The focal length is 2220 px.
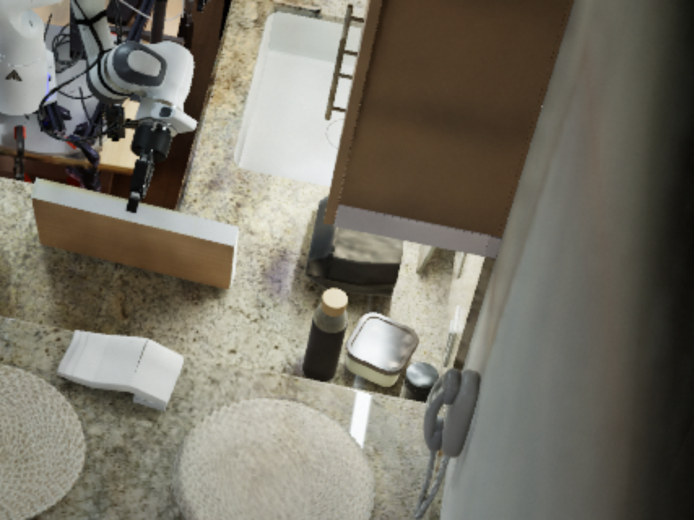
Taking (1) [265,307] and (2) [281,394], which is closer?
(2) [281,394]

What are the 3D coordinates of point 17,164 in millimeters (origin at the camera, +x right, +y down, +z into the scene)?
(-736, -212, 4941)

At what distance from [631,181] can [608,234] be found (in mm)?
115

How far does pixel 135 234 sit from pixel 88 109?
0.713 meters

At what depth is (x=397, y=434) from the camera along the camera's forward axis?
4327mm

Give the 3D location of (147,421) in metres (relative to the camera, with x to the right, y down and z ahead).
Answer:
(-0.384, 0.311, 4.257)

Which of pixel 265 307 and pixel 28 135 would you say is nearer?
pixel 265 307

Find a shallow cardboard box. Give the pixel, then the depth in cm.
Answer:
(150,249), 449.4 cm

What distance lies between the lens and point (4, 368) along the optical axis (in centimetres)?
428.4

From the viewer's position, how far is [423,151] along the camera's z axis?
151.63 inches

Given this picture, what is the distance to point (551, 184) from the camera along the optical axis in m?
3.328

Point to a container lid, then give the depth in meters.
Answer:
(371, 340), 4.540 meters

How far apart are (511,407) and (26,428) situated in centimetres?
126.9

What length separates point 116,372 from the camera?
14.012 feet

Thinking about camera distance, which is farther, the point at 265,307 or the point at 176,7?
the point at 176,7

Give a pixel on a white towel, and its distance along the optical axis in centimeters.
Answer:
(125,359), 428.9 centimeters

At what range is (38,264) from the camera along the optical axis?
4626mm

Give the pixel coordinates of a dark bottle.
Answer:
(322,346)

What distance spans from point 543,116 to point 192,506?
1.040m

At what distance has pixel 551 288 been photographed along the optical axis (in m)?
3.052

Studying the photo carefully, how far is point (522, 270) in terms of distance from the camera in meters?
3.502
